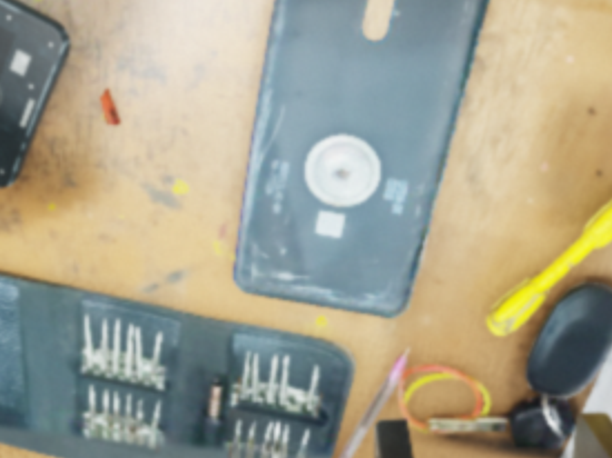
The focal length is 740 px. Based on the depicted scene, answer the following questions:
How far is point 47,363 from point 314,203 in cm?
16.1

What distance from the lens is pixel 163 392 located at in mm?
355

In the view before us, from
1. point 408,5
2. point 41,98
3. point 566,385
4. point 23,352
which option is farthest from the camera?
point 23,352

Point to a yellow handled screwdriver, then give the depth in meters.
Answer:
[524,303], 0.307 meters

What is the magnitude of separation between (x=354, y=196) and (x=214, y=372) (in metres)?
0.112

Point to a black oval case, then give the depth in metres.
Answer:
(566, 339), 0.310 metres

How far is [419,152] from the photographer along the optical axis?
0.296 metres

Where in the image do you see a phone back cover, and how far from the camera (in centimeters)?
[330, 254], 31.9 centimeters

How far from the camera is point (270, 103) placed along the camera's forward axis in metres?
0.293

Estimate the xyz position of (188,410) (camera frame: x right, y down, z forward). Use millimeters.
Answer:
(-60, 89, 358)

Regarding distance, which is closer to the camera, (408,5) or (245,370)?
(408,5)

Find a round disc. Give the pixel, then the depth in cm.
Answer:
(330, 158), 29.6 cm

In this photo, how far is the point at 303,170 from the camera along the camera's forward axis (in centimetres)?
30.4

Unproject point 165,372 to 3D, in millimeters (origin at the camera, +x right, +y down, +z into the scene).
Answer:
(-69, 68, 349)

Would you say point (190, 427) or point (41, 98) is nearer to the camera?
point (41, 98)

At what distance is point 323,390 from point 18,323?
154mm

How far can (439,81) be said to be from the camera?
0.283 m

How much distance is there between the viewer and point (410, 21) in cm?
27.5

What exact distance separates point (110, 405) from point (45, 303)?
0.064 metres

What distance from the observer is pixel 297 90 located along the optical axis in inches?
11.43

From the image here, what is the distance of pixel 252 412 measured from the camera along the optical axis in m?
0.355
